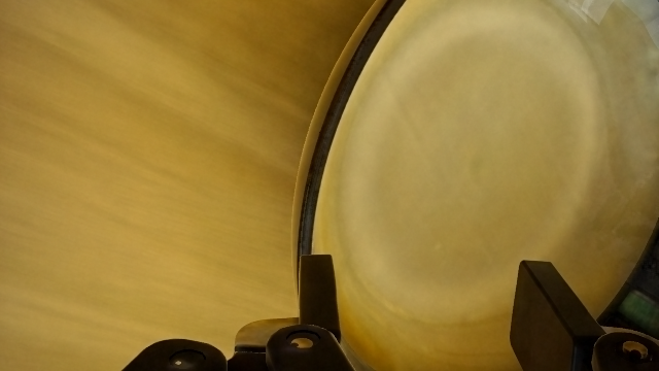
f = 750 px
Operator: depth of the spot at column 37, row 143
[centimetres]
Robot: 21.6 centimeters
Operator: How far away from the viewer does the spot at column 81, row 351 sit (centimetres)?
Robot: 24.1 centimeters
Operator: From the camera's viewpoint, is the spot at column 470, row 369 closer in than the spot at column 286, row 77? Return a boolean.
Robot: False
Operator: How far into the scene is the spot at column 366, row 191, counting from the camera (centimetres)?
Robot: 26.1 centimeters
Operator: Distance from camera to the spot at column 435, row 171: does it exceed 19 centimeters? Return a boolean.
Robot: True
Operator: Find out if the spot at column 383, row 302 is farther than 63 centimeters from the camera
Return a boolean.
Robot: False
